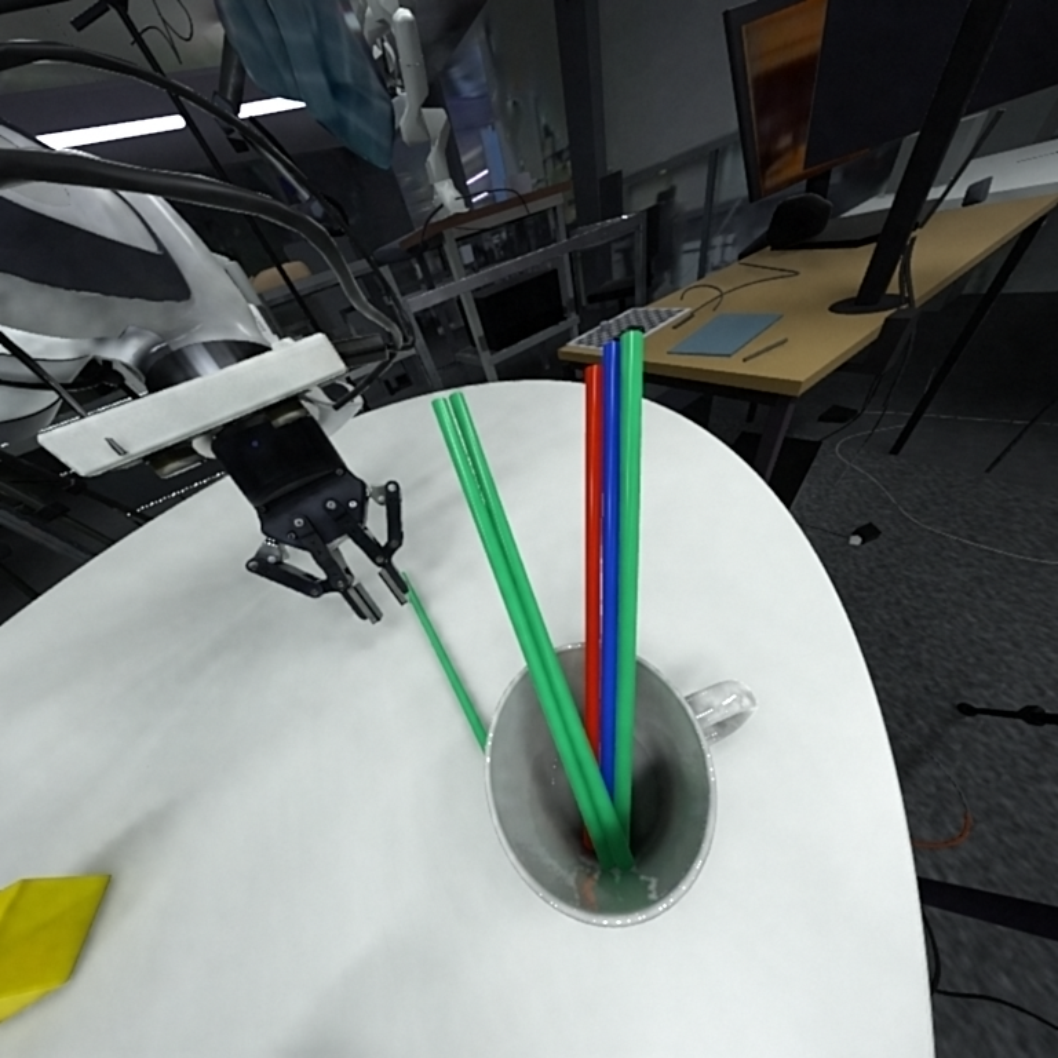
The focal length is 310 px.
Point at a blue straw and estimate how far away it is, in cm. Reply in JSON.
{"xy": [610, 349], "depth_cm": 13.0}
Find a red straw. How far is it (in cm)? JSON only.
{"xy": [591, 470], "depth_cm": 14.0}
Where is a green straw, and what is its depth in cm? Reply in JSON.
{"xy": [464, 703], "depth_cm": 24.2}
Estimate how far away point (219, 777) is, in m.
0.257
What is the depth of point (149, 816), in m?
0.249
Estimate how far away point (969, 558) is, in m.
0.909
